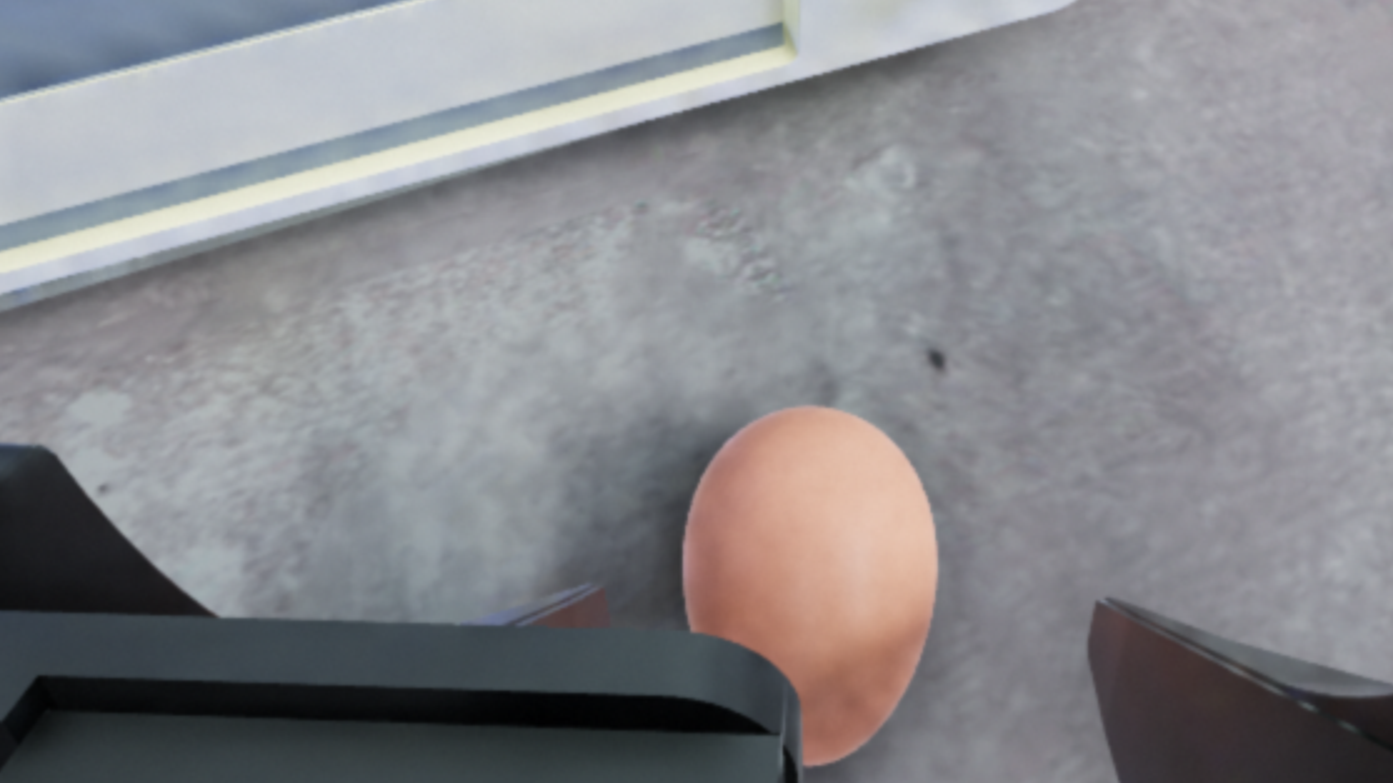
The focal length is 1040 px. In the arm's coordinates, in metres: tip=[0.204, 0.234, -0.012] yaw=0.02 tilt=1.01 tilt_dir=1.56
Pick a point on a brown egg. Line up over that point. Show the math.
Brown egg: pixel (766, 511)
Where the gripper would land: (838, 637)
Gap right in the picture ≈ -0.013 m
Gap up in the picture ≈ 0.014 m
Picture right, in the arm's axes = (cos(yaw), sin(yaw)) = (cos(0.02), sin(0.02)) = (1.000, 0.020)
Picture up, in the arm's axes = (-sin(yaw), cos(yaw)) = (-0.020, 1.000)
Move = gap right · picture right + gap up · picture up = -0.013 · (1.000, 0.020) + 0.014 · (-0.020, 1.000) = (-0.013, 0.014) m
New position = tip + move = (0.204, 0.234) + (-0.013, 0.014) = (0.191, 0.248) m
Length of the move = √((-0.013)² + 0.014²) = 0.019 m
Lined up before moving (within 0.02 m)? 0.019 < 0.02, so yes
